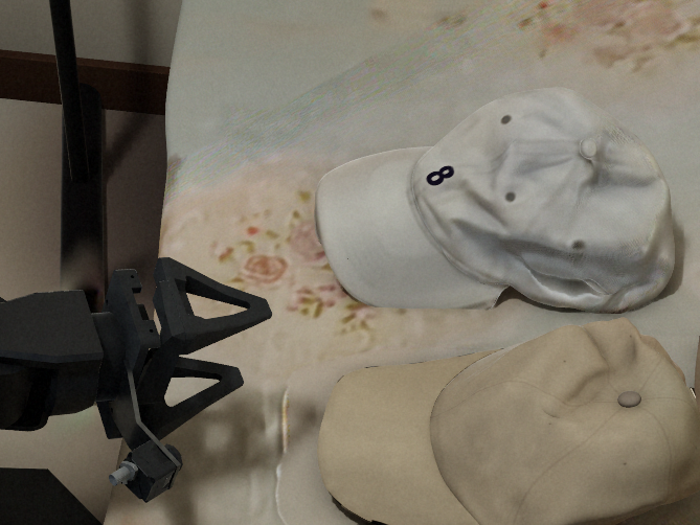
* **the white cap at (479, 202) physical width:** 16.3 centimetres
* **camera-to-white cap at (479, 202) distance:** 108.8 centimetres
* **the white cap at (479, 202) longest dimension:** 27.6 centimetres
